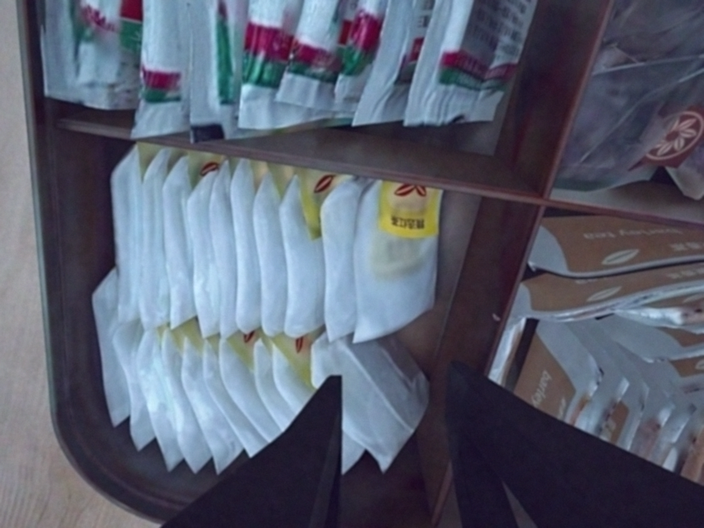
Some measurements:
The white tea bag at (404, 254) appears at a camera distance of 6.8 inches.
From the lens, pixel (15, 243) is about 7.8 inches away.
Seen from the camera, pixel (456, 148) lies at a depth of 7.1 inches.
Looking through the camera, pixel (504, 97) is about 6.8 inches away.
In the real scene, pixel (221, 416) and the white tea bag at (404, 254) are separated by 3.5 inches, point to point.
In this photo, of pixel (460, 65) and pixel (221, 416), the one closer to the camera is pixel (460, 65).
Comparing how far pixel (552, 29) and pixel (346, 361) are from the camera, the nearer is pixel (552, 29).
